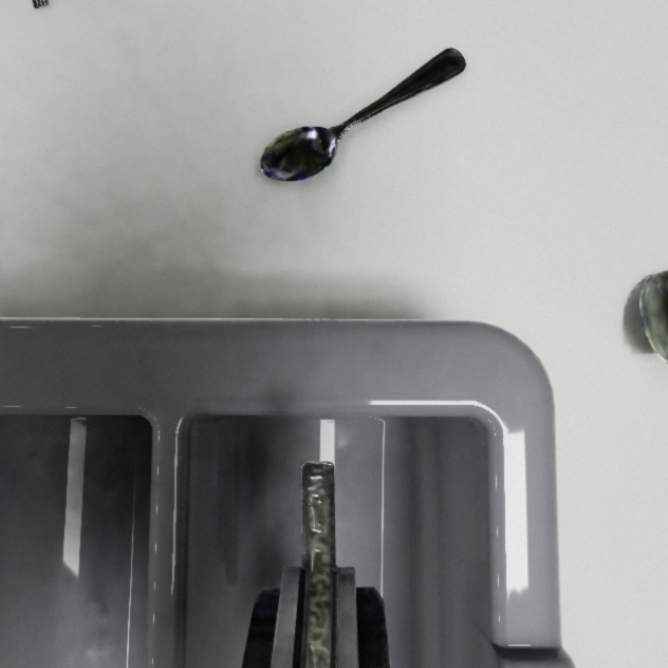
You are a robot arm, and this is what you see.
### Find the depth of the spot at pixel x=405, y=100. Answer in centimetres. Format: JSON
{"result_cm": 28.8}

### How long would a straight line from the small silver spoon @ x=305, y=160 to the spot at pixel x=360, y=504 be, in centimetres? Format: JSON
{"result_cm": 19.8}

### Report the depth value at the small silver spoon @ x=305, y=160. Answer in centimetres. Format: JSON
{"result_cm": 28.6}

